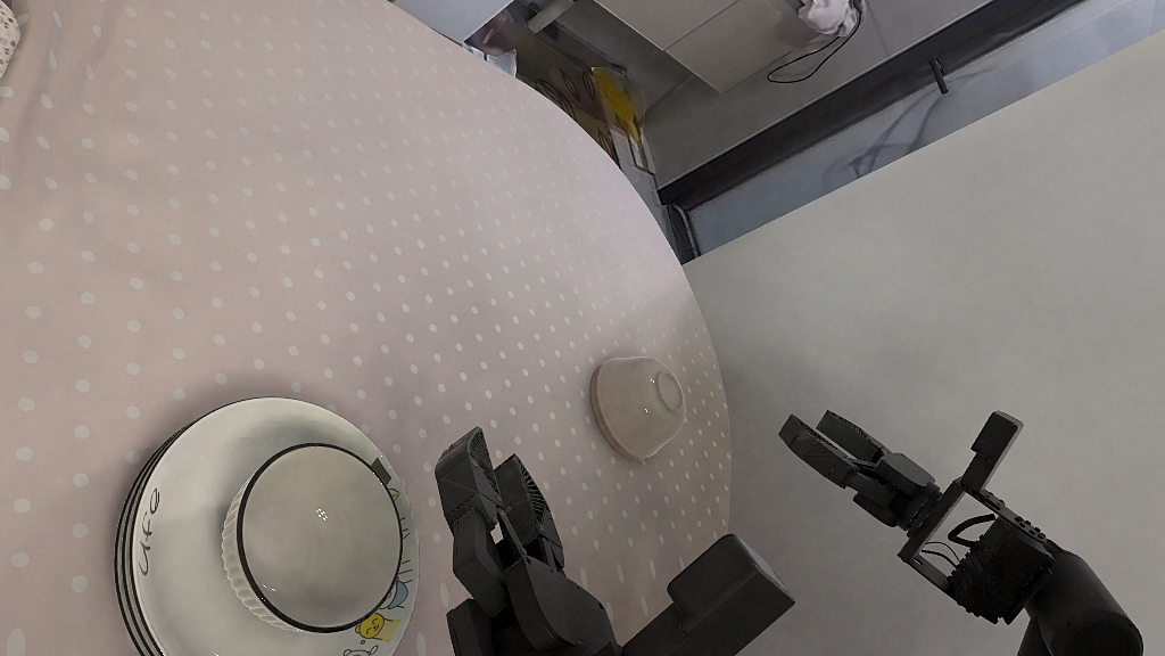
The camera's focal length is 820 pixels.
With the gripper opened to 0.07 m, will the white ribbed bowl at <330, 513> fit between the fingers? (yes/no)
=> no
How far into the scene is the white ribbed bowl at <330, 513>, counting from the camera? Reply in plain English.
=> Approximately 0.576 m.
How far into the scene is the pinkish-grey bowl at <645, 401>, counting from the camera? Reply in plain English.
=> 0.921 m, roughly.
